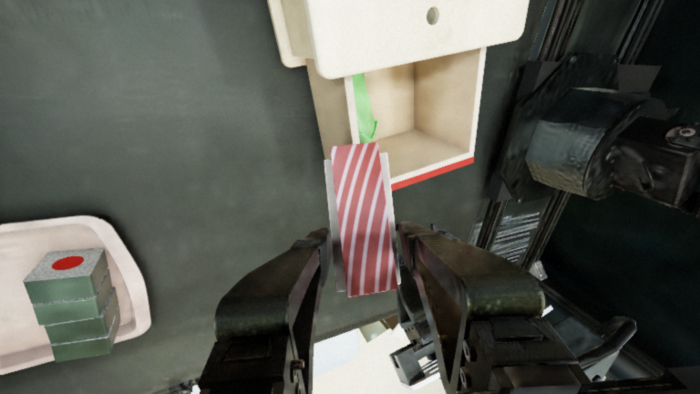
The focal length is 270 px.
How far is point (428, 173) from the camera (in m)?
0.231
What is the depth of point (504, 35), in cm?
18.3
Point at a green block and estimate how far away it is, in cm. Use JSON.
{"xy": [44, 312], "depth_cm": 21.3}
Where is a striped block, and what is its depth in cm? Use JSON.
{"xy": [369, 276], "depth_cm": 13.0}
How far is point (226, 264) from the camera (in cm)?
30.5
